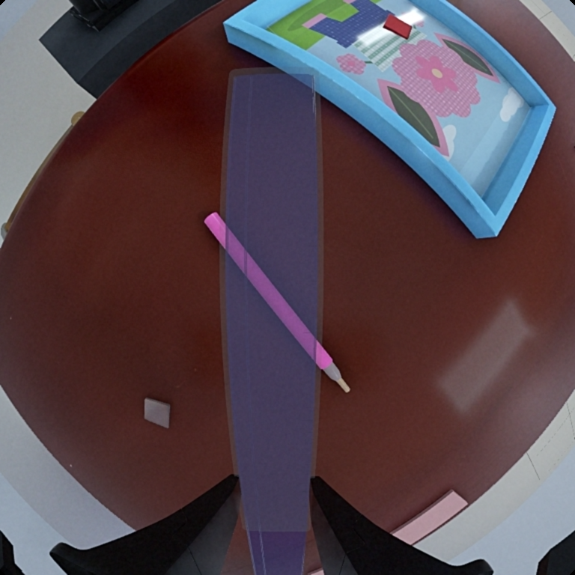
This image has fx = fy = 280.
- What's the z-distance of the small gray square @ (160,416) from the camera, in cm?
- Approx. 13.6 centimetres.
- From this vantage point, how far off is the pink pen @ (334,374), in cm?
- Approx. 12.8 centimetres.
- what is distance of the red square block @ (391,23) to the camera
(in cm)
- Approx. 10.9 centimetres.
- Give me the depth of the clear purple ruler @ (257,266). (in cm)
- Approx. 8.4 centimetres.
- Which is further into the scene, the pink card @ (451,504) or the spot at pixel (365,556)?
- The pink card @ (451,504).
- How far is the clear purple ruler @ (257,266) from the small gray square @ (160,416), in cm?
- Approx. 11.5 centimetres.
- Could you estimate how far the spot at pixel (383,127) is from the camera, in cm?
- Approx. 11.2 centimetres.
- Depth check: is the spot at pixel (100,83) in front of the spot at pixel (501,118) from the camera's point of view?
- No.
